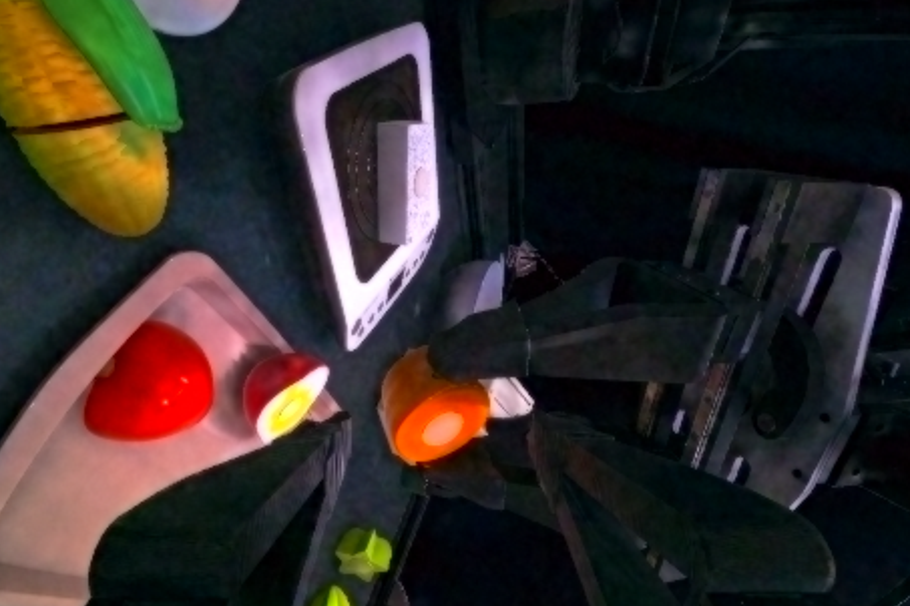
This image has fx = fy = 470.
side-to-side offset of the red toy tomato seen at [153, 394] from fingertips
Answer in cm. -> Left: 10.9 cm
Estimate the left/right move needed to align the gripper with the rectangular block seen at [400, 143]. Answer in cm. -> Left: 1.4 cm
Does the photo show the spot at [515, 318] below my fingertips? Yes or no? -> No
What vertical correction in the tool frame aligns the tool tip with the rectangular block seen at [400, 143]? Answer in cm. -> Up: 7.0 cm
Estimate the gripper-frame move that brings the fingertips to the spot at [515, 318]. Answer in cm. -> Right: 2.3 cm, then up: 3.1 cm, then forward: 0.8 cm
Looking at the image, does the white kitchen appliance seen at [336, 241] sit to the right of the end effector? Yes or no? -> No
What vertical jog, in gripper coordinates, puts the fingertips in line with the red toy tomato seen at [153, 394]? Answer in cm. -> Down: 1.2 cm
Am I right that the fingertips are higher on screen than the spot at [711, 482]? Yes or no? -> Yes
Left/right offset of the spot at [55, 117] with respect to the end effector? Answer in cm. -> Left: 10.5 cm
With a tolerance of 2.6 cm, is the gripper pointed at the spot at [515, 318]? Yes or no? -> No
